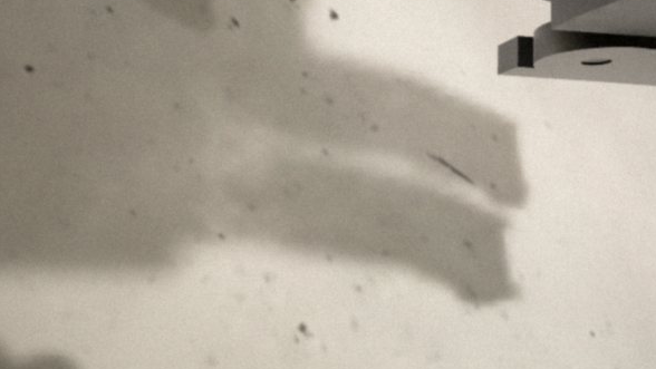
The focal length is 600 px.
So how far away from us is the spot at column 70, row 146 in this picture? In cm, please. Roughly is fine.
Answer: 17
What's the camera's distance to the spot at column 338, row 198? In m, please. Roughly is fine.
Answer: 0.20
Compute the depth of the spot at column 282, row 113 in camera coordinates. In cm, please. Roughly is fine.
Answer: 20
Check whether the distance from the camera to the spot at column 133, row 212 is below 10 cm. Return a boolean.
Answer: false
